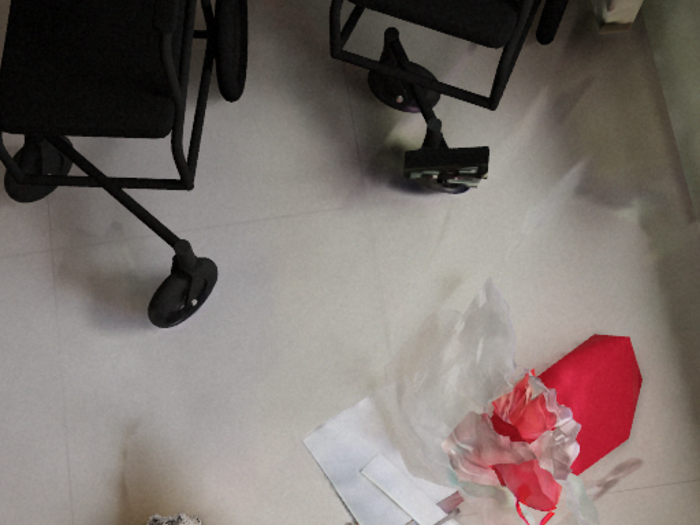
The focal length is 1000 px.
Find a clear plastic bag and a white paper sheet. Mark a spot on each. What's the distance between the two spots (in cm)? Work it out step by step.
Clear plastic bag: at (496, 450), depth ≈ 224.0 cm
White paper sheet: at (357, 423), depth ≈ 238.1 cm
Offset in the image plane ≈ 31.0 cm
Depth offset = 238.1 − 224.0 = 14.1 cm
Total distance = √(offset in the image plane² + depth offset²) = √(31.0² + 14.1²) = 34.1 cm
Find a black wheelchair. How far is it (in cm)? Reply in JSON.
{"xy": [99, 37], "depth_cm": 207.8}
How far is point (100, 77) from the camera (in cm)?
205.5
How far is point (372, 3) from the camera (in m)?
2.094
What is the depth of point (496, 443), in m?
2.230
